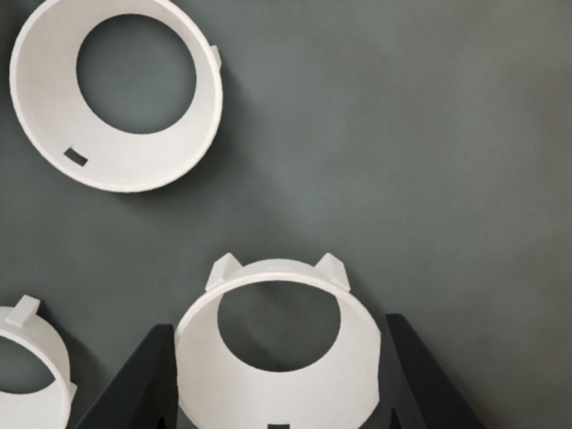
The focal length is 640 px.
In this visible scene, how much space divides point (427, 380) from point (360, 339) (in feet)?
0.115

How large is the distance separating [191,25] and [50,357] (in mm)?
79

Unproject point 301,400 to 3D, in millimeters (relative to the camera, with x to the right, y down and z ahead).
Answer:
(3, 37, 129)

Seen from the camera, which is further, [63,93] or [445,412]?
[63,93]

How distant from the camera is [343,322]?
0.422 ft

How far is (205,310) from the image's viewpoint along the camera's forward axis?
0.122 meters

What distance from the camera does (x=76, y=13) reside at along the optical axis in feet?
0.395

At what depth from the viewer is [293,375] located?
0.437 feet

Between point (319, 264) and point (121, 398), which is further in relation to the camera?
point (319, 264)

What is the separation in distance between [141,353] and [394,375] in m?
0.039

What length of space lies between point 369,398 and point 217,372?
0.031 meters

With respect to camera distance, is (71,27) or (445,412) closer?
(445,412)

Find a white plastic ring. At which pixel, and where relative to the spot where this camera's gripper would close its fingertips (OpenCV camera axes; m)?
[202, 367], offset (-0.015, 0.007, 0.011)

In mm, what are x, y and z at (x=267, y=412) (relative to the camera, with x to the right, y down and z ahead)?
(-4, 39, 127)

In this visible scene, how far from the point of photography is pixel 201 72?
0.130 meters

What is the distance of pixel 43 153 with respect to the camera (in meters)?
0.122

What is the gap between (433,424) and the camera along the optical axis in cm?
7.8

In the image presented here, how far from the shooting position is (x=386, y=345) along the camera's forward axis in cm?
10.4
